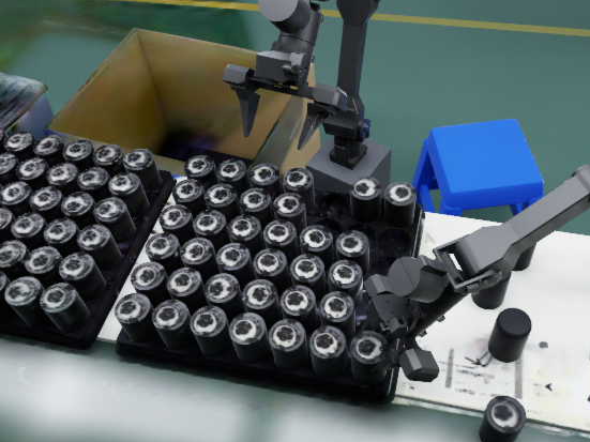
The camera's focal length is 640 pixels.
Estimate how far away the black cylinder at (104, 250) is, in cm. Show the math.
Physical span ≈ 9.2 cm
Opposite edges: (83, 228), (117, 264)
Span in the image = √((117 - 83)² + (264 - 228)²) = 50 px
Depth = focal length × physical span / span in the image = 640 × 9.2 / 50 = 117.8 cm
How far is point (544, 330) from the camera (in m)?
1.15
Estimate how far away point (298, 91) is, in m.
0.96
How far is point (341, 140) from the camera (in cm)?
135.4
